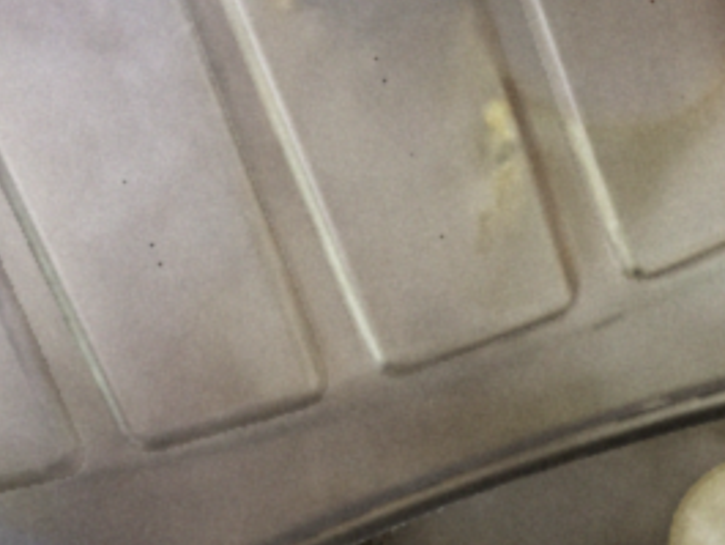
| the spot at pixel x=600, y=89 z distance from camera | 12.3 inches |
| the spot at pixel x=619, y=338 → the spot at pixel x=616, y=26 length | 3.1 inches |
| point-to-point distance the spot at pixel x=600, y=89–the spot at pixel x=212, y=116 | 3.7 inches |
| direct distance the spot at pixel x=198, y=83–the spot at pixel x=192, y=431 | 3.5 inches |
